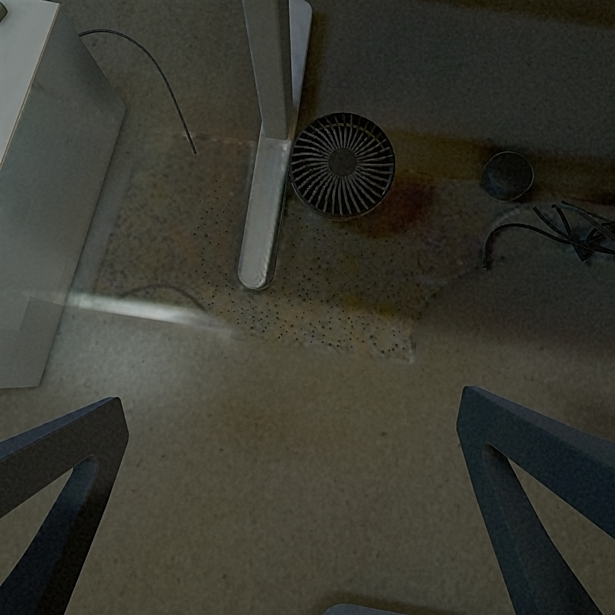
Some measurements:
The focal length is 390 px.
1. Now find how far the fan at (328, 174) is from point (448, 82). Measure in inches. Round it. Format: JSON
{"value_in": 16}
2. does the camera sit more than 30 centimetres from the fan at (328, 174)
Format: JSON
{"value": true}
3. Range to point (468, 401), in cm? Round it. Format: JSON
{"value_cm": 10}
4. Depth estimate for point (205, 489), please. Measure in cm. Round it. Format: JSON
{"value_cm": 73}
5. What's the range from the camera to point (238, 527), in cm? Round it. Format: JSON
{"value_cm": 72}
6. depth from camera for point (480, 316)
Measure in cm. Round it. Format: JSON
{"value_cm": 79}
